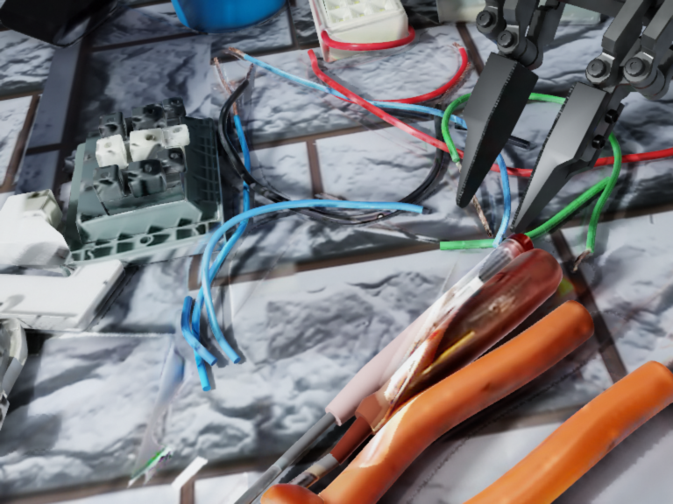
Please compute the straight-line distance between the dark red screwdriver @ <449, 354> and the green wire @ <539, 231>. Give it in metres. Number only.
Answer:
0.083
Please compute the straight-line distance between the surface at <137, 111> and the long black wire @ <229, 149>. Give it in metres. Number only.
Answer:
0.046
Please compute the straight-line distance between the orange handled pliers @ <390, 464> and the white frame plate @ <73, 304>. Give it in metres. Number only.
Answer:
0.154
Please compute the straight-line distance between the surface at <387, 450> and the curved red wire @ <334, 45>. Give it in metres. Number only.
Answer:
0.248
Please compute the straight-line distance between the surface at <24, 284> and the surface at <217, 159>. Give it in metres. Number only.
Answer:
0.110
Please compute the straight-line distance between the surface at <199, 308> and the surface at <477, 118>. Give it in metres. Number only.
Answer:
0.134
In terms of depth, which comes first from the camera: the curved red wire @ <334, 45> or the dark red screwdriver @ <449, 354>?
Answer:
dark red screwdriver
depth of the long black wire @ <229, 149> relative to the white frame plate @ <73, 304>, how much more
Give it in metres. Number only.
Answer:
0.057
